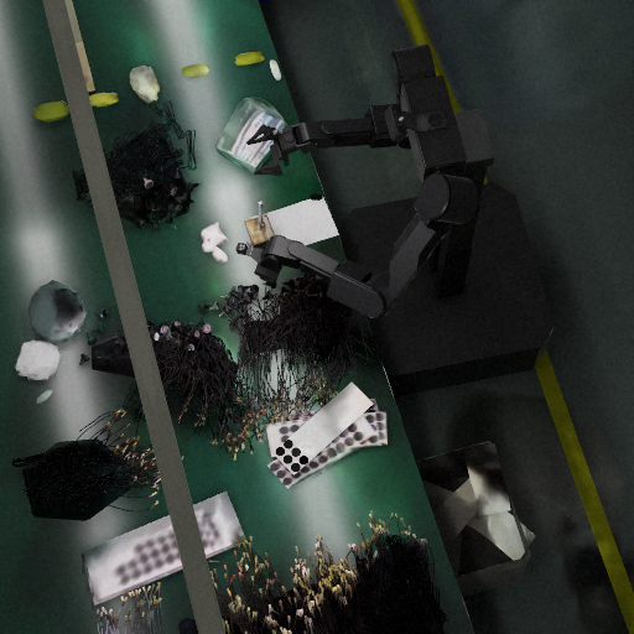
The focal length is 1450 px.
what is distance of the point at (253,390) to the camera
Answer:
about 4.06 m
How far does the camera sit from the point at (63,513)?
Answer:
about 3.91 m
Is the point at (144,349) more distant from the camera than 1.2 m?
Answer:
yes
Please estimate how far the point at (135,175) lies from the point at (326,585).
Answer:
about 1.34 m
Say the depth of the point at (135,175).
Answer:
about 4.29 m
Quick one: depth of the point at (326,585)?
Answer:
about 3.82 m
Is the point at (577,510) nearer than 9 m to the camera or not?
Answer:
yes
